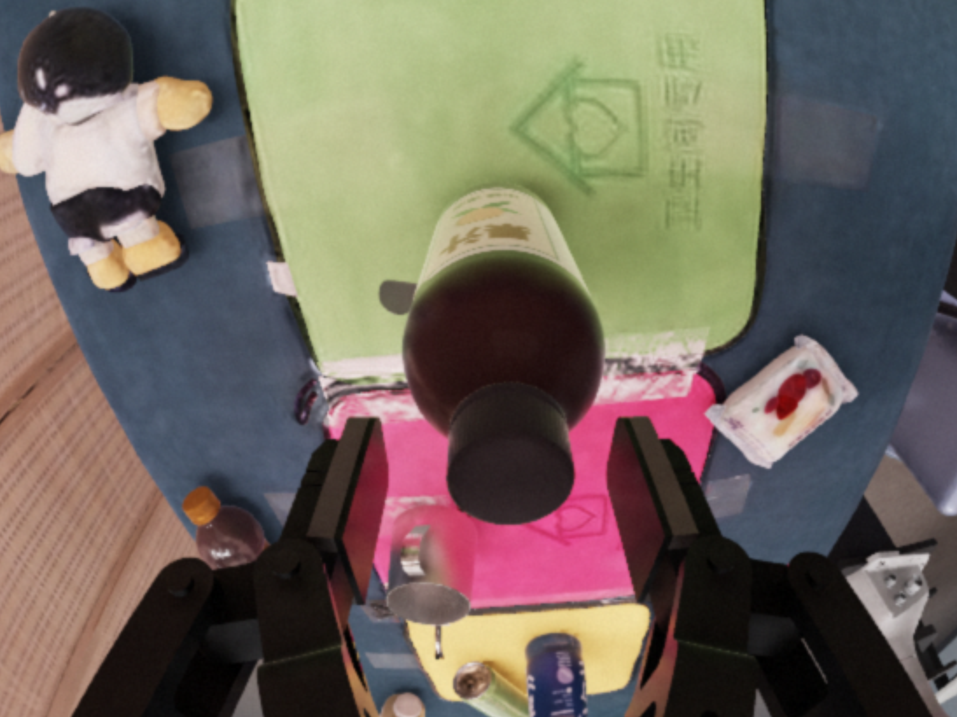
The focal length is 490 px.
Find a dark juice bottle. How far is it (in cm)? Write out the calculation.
Location: (518, 257)
Opposite edges: (402, 348), (586, 287)
Apparent size = sqrt((586 - 402)**2 + (348 - 287)**2) = 194 px
Physical size ~ 5.8 cm
Depth = focal length * physical size / apparent size = 490 * 5.8 / 194 = 14.6 cm
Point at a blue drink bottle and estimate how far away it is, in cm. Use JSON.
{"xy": [548, 672], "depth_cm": 47.5}
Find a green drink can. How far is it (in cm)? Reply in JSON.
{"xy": [492, 696], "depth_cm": 53.3}
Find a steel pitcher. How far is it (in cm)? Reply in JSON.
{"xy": [427, 532], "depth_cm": 36.7}
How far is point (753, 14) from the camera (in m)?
0.185
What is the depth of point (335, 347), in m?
0.310
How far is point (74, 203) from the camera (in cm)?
20.4
